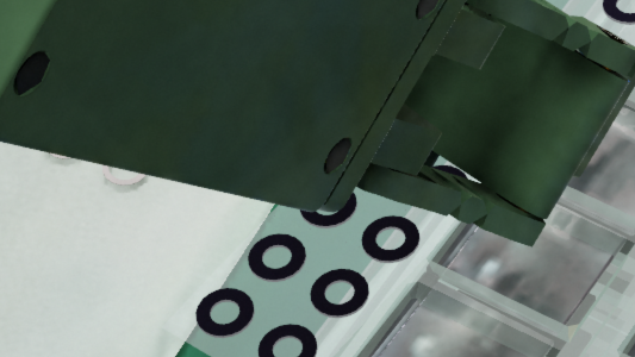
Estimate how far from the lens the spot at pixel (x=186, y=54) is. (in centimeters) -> 36.9 cm
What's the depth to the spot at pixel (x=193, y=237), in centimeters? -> 65.0 cm
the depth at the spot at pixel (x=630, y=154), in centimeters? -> 61.7 cm
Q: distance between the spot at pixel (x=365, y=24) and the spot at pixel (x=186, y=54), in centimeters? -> 3.9 cm
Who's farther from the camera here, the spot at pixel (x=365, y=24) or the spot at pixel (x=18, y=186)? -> the spot at pixel (x=18, y=186)
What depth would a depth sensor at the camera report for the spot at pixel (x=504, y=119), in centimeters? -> 47.6 cm
